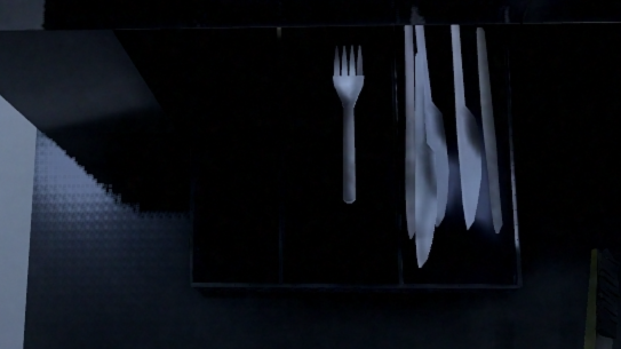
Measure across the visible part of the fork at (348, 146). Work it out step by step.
Real span ~ 10.5 cm
Opposite edges: (348, 75), (348, 202)
Apparent span = 202 - 75 = 127 px
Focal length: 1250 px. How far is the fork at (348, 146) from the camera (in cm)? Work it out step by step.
Depth = focal length * real span / apparent span = 1250 * 10.5 / 127 = 103.3 cm
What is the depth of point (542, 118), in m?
1.02
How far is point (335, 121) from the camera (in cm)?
102.6
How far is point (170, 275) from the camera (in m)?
1.01
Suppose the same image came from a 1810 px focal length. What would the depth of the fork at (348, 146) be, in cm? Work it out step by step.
Depth = focal length * real span / apparent span = 1810 * 10.5 / 127 = 149.6 cm
